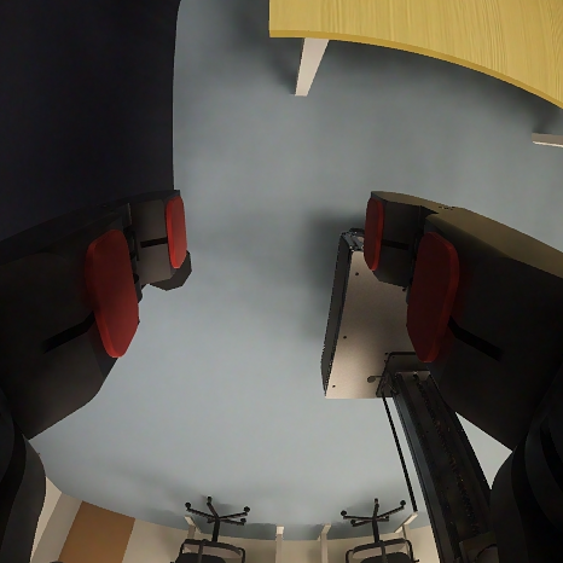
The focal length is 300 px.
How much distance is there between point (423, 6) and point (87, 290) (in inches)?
17.60

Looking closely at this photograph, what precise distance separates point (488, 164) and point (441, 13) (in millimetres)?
1000

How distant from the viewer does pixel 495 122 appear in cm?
88.9

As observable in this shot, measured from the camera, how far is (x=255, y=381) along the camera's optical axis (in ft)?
4.778

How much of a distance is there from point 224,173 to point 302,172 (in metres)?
0.286

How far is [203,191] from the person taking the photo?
1.060 m

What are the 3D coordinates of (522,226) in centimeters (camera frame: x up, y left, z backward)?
(25.6, -113.8, -107.2)

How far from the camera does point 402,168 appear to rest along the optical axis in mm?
1006

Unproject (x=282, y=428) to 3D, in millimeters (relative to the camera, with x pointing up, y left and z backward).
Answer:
(-870, -8, -1625)

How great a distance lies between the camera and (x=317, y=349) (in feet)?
4.467

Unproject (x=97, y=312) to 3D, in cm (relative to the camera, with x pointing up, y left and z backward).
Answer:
(-0.8, 4.6, -6.4)

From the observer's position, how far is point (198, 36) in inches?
31.48

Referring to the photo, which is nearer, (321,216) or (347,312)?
(347,312)

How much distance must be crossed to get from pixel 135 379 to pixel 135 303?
1.699m

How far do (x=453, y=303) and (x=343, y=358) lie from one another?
0.842 meters

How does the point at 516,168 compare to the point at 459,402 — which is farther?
the point at 516,168

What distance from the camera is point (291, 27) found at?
257 millimetres

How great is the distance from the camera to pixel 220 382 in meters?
1.468

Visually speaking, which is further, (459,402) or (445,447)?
(445,447)

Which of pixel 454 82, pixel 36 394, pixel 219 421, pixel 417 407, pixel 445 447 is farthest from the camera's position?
pixel 219 421

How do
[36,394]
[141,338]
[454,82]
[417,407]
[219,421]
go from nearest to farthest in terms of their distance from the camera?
[36,394], [417,407], [454,82], [141,338], [219,421]

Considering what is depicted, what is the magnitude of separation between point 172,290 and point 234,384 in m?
0.596

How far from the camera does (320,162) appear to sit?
1.010 metres
